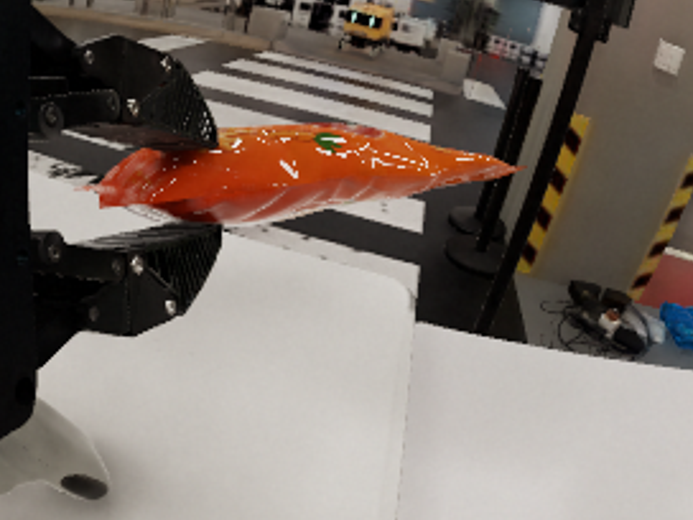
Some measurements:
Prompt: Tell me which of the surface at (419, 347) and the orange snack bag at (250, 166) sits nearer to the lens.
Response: The orange snack bag at (250, 166), by the look of it.

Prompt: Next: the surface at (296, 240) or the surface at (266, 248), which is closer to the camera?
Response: The surface at (266, 248) is in front.

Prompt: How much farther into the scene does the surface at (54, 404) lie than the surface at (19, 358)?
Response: Close to 0.262m.

